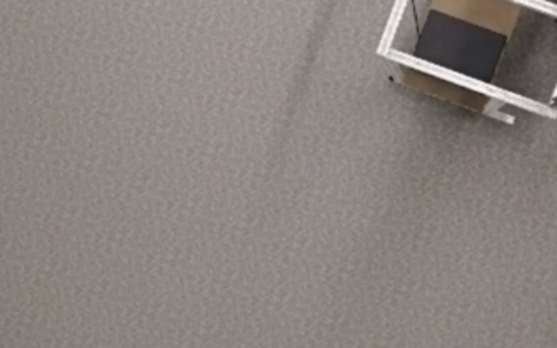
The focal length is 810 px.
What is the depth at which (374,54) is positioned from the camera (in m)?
2.210

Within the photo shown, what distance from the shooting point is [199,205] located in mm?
2315

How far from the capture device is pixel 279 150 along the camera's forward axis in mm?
2267

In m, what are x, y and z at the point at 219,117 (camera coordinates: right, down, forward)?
(-0.163, -0.159, 2.297)

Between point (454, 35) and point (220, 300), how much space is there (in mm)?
974

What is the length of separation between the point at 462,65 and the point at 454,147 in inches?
11.14

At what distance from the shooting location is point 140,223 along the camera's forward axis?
2.348 metres

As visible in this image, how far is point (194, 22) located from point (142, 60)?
18.2cm

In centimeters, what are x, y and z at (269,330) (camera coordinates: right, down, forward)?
(-2.3, 43.4, 228.6)

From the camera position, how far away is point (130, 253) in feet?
7.729

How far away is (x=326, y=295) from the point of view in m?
2.253

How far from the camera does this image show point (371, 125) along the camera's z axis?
2.217 metres

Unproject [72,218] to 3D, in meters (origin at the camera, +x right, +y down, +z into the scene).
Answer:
(-0.577, 0.125, 2.386)

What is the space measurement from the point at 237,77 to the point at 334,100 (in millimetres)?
280

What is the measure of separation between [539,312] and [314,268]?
62.4 cm

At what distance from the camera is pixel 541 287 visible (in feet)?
7.021

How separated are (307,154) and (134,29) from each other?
0.606 m

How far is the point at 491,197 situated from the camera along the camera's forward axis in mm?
2159
